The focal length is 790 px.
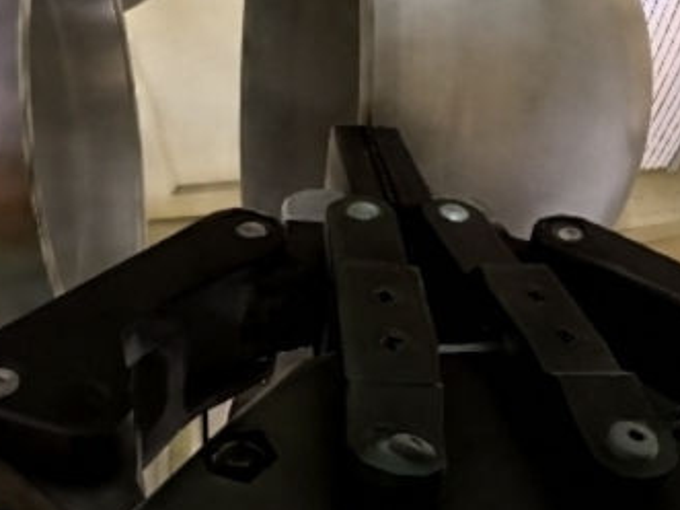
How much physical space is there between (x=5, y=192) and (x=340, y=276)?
12.2 centimetres

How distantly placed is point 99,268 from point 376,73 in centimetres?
20.0

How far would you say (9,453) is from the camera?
0.083m

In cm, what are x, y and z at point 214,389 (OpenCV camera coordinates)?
(-1.9, 2.1, 11.9)

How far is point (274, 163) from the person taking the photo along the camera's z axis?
1.189 feet

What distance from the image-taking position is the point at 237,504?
0.252 ft

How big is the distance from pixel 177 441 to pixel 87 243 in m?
1.210

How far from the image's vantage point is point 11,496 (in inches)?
3.37

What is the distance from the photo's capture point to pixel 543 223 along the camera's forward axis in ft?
0.429

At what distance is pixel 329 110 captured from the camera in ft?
1.208

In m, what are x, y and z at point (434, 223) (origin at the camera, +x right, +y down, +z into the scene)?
(0.015, -0.005, 0.126)

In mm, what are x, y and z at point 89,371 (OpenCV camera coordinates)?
(-28, 14, 86)

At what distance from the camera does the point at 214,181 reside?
1.494m

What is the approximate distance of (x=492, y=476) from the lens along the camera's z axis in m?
0.084

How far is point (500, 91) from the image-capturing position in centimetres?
18.0
